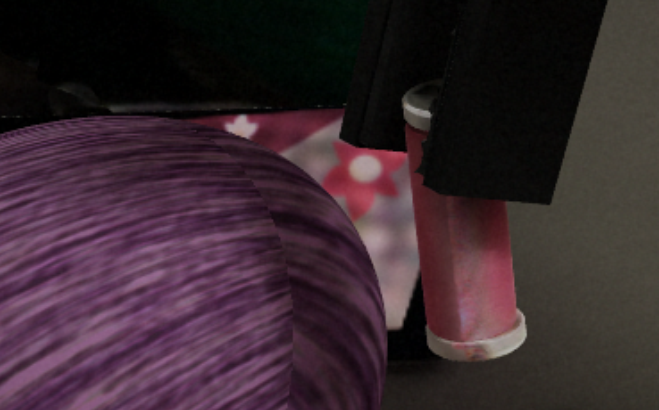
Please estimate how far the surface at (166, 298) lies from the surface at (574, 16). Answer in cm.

11 centimetres.

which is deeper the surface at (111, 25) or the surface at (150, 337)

The surface at (111, 25).

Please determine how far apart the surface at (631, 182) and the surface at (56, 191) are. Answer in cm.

29 centimetres.

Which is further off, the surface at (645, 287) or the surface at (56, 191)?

The surface at (645, 287).

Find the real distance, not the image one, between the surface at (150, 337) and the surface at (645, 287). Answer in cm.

25 centimetres.

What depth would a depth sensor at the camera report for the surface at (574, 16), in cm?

54 centimetres.

